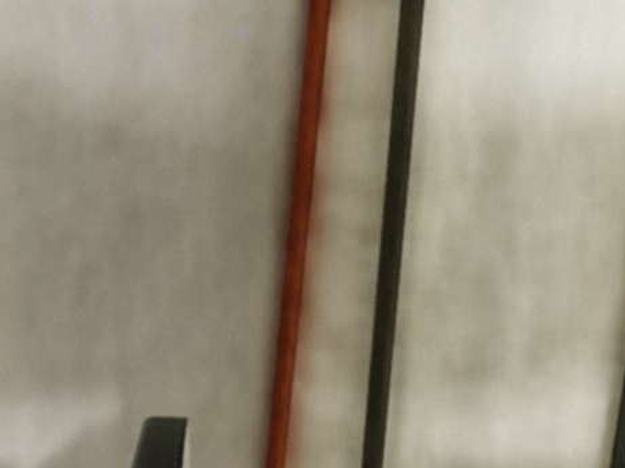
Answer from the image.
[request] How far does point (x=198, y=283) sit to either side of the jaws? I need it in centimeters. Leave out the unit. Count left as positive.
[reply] +4.5
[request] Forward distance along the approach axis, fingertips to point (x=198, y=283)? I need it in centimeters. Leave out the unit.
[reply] 4.3
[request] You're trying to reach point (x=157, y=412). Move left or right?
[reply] left
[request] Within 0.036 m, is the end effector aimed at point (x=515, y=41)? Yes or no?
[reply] no
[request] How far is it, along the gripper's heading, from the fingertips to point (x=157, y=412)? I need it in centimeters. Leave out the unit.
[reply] 3.1
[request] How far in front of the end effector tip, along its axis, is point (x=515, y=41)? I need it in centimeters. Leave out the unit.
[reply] 0.9
